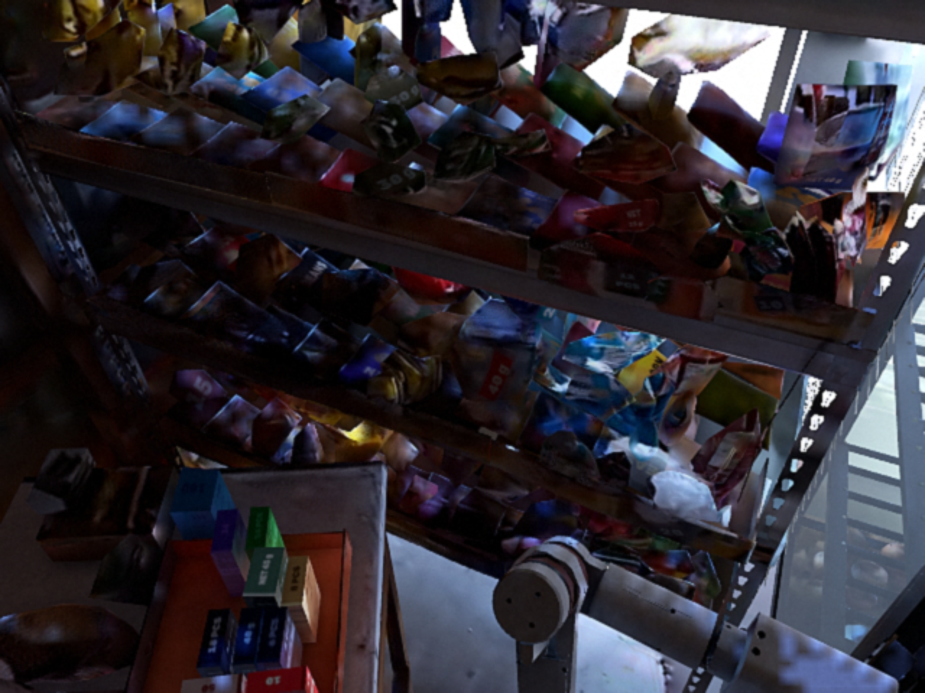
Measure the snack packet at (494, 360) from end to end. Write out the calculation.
Physical span ≈ 13.6 cm
Opposite edges: (462, 326), (524, 392)
Span in pixels = √((524 − 462)² + (392 − 326)²) = 91 px
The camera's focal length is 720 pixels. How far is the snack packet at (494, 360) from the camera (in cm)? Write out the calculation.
Depth = focal length × physical span ÷ span in pixels = 720 × 13.6 ÷ 91 = 107.6 cm
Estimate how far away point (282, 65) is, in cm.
112.3
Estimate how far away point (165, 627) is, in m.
0.78
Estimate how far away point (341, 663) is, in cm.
72.9
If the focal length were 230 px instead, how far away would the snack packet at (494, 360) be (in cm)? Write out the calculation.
Depth = focal length × physical span ÷ span in pixels = 230 × 13.6 ÷ 91 = 34.4 cm
